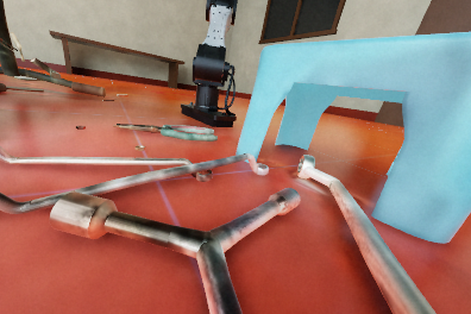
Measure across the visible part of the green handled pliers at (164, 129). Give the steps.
Actual size ≈ 16.7 cm
Edge pixels: (115, 124), (217, 136)
Size in pixels = √((217 - 115)² + (136 - 124)²) = 103 px
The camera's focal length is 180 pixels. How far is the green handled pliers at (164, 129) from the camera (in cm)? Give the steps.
Distance from the camera = focal length × actual size / size in pixels = 180 × 16.7 / 103 = 29.2 cm
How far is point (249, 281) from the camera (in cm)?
8.7
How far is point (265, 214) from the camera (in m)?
0.119
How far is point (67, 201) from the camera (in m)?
0.092
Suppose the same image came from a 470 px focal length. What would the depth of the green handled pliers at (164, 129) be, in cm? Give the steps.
Distance from the camera = focal length × actual size / size in pixels = 470 × 16.7 / 103 = 76.2 cm
